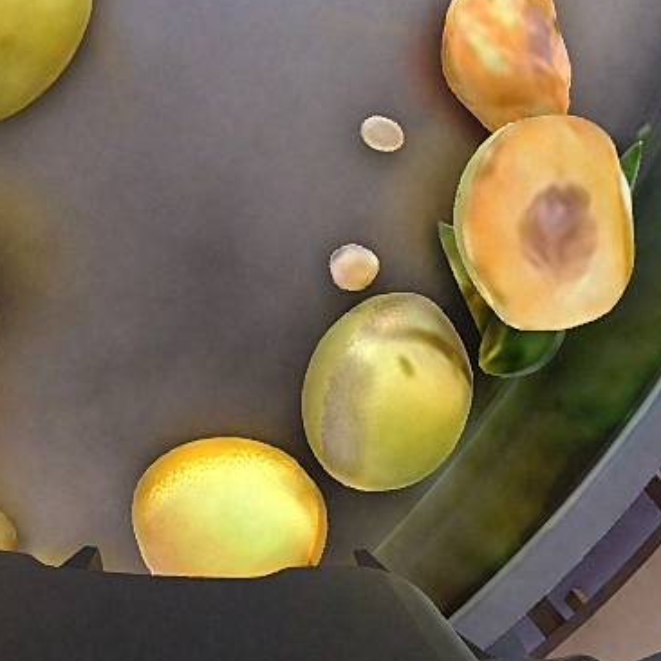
the depth at the spot at (651,555)?
about 20 in

what depth is the spot at (562,136) at
about 4 in

Report the depth value at the spot at (80,38).
about 4 in

